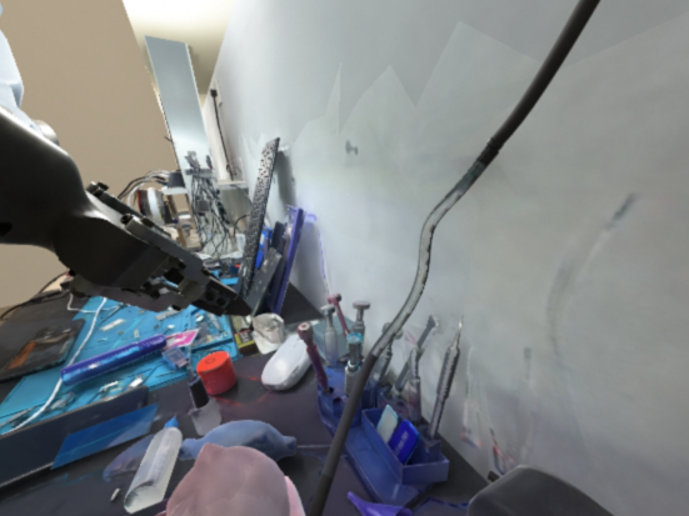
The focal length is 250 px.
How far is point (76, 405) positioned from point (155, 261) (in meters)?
0.39

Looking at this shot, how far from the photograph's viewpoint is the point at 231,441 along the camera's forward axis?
233 millimetres

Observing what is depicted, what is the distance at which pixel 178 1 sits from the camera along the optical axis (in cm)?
57.5

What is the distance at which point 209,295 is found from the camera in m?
0.17

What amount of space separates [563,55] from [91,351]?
0.69 m

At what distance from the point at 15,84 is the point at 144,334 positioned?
44.4cm

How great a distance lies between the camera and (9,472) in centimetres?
25.1

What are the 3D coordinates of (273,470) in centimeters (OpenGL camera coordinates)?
(-3.9, -11.9, -13.5)

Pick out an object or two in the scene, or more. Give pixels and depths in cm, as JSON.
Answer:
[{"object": "black phone", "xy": [29, 456], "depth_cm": 26.5}, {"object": "blue film sheet", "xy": [84, 440], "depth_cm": 27.6}]

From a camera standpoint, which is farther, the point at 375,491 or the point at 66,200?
the point at 375,491

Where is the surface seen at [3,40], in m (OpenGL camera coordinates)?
(-0.558, 0.354, -0.445)

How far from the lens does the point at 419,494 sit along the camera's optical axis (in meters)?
0.22

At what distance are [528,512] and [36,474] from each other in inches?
17.10

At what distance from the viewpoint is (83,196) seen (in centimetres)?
11.3

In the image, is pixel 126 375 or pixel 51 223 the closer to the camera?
pixel 51 223

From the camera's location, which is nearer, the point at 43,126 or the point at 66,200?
the point at 66,200

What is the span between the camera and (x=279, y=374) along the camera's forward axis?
34.7cm

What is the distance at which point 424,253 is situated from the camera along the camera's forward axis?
0.575ft
